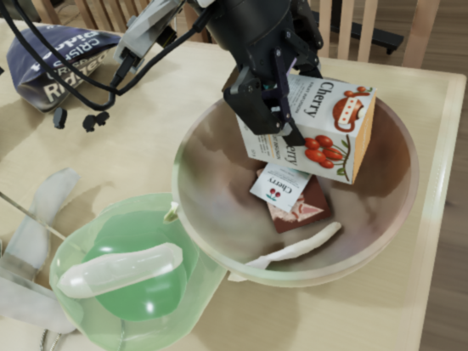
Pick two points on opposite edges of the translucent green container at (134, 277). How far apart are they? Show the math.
Physical span ≈ 16.0 cm
Opposite edges: (93, 220), (179, 339)
Span in pixels = √((179 − 93)² + (339 − 220)²) = 147 px
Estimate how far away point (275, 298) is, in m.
0.47
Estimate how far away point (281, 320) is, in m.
0.45
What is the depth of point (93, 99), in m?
0.72
